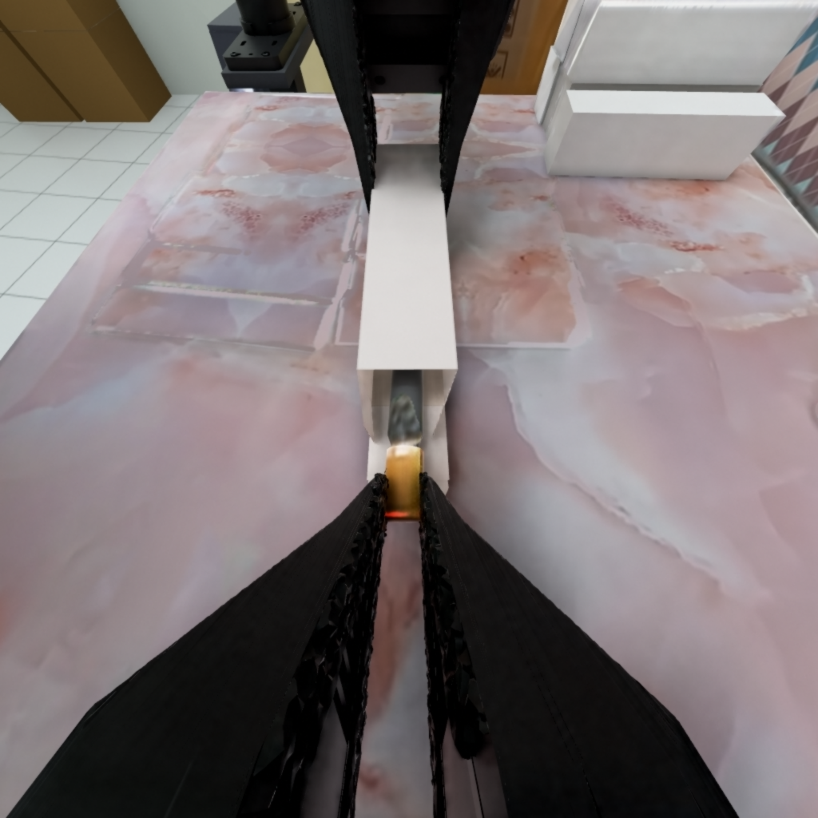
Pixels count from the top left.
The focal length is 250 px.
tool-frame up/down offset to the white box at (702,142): 7in up.
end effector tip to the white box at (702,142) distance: 15in.
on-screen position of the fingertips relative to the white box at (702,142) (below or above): Below.
